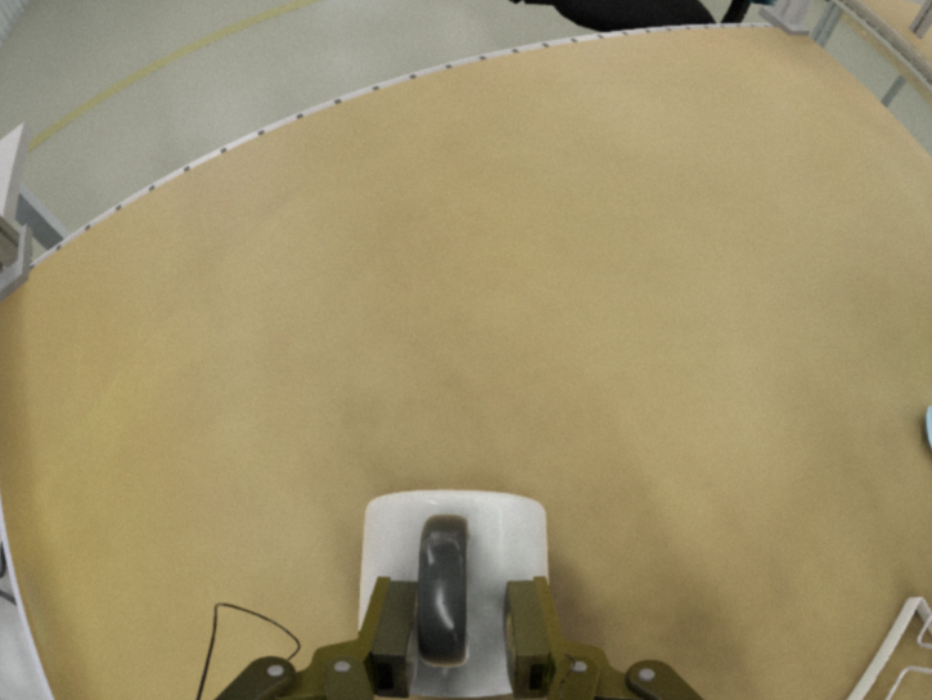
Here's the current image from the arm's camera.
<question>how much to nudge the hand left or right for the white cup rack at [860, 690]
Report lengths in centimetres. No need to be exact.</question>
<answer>For the white cup rack at [860, 690]: 29 centimetres right.</answer>
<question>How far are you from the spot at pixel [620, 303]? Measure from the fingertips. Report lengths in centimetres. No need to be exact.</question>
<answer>Around 23 centimetres, I'd say.</answer>
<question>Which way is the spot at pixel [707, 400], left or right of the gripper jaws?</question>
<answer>For the spot at pixel [707, 400], it's right.</answer>
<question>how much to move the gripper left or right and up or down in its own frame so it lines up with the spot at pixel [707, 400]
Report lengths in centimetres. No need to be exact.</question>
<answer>The sideways and vertical offset from the gripper's axis to the spot at pixel [707, 400] is 16 centimetres right and 5 centimetres up.</answer>
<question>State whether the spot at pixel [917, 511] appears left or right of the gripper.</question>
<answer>Going by the photo, right.</answer>
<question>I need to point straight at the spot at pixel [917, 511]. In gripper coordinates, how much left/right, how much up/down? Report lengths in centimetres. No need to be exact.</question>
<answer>Aligning the claw with the spot at pixel [917, 511] in the gripper frame takes 37 centimetres right and 4 centimetres down.</answer>
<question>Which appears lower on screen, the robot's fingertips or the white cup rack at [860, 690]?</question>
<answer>The white cup rack at [860, 690] is lower in the camera image.</answer>
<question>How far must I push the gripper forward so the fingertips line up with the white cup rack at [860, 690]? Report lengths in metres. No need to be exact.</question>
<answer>Roughly 0.02 metres.</answer>
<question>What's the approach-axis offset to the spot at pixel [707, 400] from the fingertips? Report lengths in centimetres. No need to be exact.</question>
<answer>About 13 centimetres, forward only.</answer>
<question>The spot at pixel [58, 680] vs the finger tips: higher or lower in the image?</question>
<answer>In the image, the spot at pixel [58, 680] appears lower than the finger tips.</answer>
